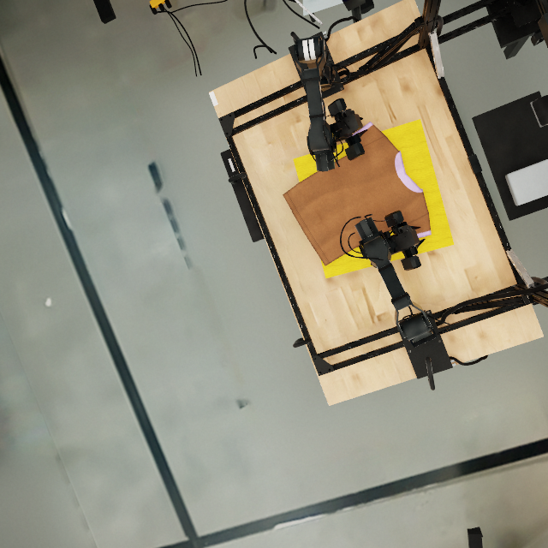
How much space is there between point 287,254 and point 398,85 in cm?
69.7

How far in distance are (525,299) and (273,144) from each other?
38.81 inches

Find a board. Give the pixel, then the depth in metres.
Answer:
(415, 156), 1.809 metres

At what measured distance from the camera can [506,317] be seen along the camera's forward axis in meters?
1.89

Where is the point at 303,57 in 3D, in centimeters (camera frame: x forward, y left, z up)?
(154.4, -8.2, 59.8)

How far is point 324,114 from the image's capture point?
1566mm

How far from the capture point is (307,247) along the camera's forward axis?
2.01 metres

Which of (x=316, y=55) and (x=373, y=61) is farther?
(x=373, y=61)

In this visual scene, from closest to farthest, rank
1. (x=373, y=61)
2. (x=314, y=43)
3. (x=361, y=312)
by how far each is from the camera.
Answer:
(x=314, y=43), (x=373, y=61), (x=361, y=312)

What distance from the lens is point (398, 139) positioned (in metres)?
1.82

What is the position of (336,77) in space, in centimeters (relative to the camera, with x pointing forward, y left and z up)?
(191.6, -21.6, 67.5)

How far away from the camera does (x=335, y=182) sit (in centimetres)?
186.2

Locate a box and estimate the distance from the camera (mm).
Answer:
(531, 181), 1815 mm

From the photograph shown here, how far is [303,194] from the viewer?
1.89 meters

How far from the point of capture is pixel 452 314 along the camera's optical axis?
1.93 m

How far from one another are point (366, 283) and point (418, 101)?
646 mm

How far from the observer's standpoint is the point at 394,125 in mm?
1915

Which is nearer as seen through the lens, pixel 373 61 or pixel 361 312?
pixel 373 61

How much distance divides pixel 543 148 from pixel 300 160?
2.619 feet
